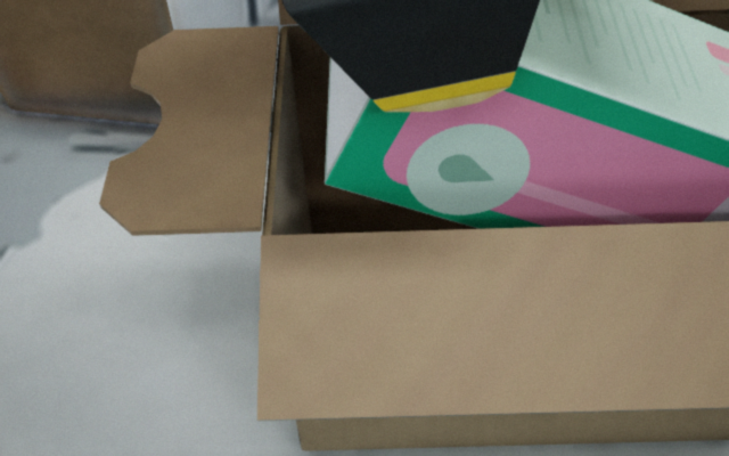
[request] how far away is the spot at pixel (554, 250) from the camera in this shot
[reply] 25 cm.
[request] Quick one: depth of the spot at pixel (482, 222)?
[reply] 29 cm.
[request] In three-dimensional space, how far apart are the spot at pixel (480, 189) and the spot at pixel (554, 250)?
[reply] 4 cm.
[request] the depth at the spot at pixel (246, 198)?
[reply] 27 cm.
